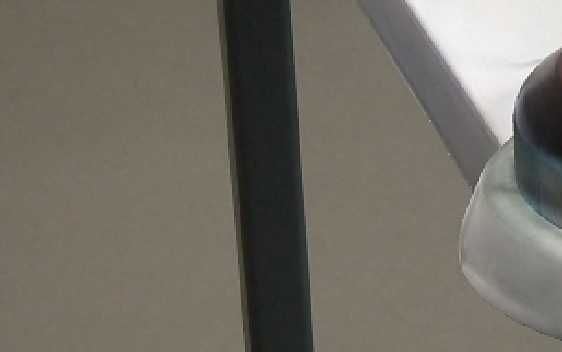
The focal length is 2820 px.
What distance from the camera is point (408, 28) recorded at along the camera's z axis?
768mm

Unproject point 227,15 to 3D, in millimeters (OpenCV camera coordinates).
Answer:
(-24, -72, 1264)

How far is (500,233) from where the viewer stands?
1.924 feet

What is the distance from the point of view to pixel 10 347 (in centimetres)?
227.4

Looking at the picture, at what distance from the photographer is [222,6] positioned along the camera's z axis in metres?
1.268

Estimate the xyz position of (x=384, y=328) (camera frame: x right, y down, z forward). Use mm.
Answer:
(83, 122, 2257)

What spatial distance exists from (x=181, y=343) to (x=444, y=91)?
1543 millimetres

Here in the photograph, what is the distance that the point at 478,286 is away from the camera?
59.2 cm

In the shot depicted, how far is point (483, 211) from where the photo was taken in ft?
1.957

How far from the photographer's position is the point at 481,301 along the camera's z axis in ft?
7.518

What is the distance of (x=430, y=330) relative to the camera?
2.249 m

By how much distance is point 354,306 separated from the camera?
229.8cm

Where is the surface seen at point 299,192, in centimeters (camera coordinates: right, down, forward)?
(0.9, 0.8, 130.4)
